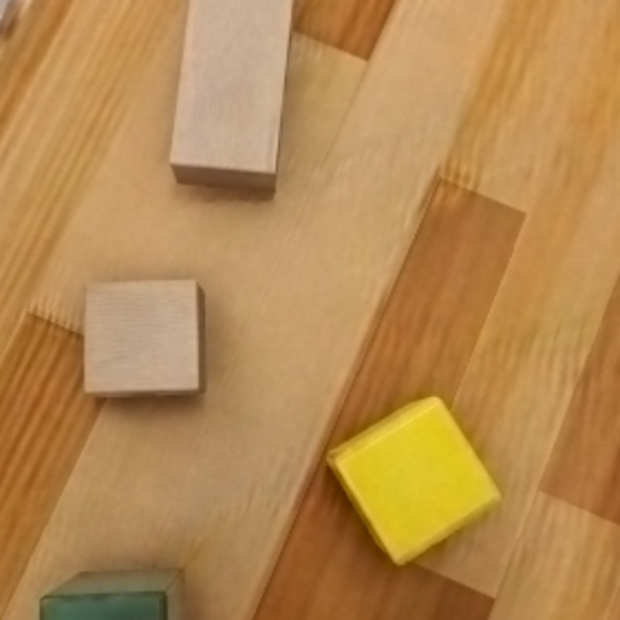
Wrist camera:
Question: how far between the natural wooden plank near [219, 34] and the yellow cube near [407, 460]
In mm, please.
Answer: 127 mm

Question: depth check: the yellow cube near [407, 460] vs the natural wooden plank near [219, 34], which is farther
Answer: the natural wooden plank

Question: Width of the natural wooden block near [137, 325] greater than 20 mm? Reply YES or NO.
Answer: YES

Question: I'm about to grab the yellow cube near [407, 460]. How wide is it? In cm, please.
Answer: 3.2 cm

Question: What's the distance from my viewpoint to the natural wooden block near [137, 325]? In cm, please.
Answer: 17.2 cm

